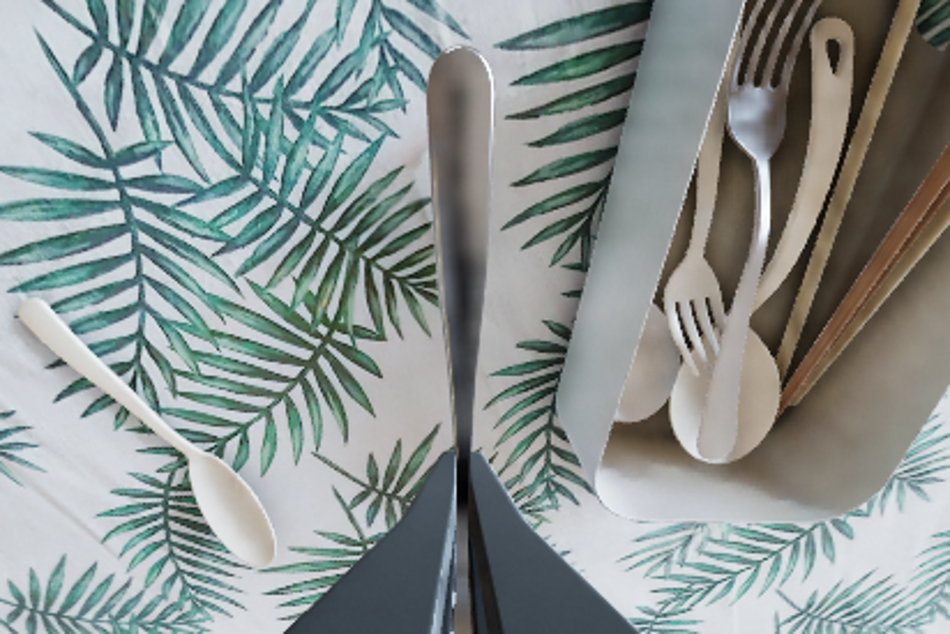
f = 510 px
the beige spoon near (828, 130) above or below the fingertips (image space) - above
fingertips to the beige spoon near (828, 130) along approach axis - 11.1 cm
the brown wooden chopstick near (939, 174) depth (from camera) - 16.4 cm
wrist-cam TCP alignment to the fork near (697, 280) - 10.2 cm right; 0.1 cm up
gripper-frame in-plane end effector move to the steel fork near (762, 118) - 10.9 cm right; 6.6 cm up
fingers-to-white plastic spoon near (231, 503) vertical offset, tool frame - 11.2 cm down
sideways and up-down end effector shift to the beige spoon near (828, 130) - 12.8 cm right; 6.3 cm up
